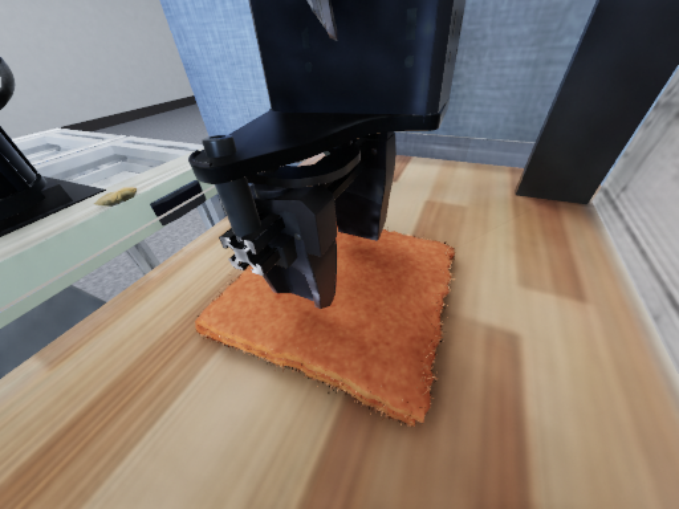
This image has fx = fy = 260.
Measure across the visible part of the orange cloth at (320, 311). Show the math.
True size ≈ 10.6 cm
Edge pixels: (218, 290), (442, 337)
Apparent size = √((442 - 218)² + (337 - 290)²) = 229 px
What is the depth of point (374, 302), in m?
0.115
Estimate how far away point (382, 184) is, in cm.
11.4
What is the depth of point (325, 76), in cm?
6.3
